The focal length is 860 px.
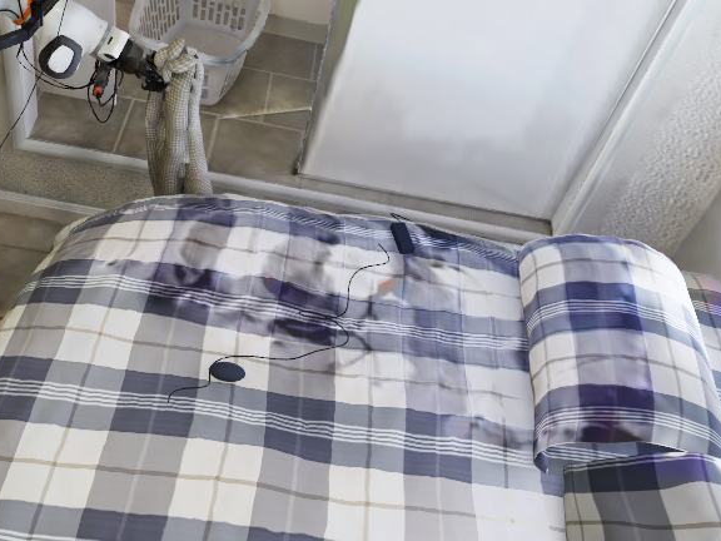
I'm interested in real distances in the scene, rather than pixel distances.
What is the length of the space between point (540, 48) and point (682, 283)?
2.613 ft

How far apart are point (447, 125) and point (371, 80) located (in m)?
0.30

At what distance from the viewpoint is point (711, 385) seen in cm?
205.7

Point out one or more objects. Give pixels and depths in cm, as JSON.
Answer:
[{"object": "laundry basket", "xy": [217, 40], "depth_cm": 331.5}, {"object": "pillow", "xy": [586, 334], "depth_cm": 201.2}, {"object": "checkered towel", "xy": [179, 108], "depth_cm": 210.2}]

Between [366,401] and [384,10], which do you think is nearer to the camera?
[366,401]

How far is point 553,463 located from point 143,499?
0.92 meters

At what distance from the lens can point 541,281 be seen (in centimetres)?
216.4

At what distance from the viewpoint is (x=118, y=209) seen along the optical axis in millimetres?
2283

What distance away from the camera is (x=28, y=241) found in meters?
2.95

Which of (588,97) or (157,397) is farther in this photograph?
(588,97)

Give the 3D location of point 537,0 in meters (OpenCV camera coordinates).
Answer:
(0.492, -0.751, 2.407)

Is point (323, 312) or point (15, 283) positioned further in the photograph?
point (15, 283)

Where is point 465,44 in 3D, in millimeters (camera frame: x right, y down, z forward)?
(305, -661, 2519)

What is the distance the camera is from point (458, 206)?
2996 millimetres

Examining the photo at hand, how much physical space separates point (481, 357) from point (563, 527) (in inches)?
17.92

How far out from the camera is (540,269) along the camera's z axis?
7.191ft

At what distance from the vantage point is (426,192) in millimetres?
2960

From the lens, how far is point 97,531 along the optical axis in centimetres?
163.4
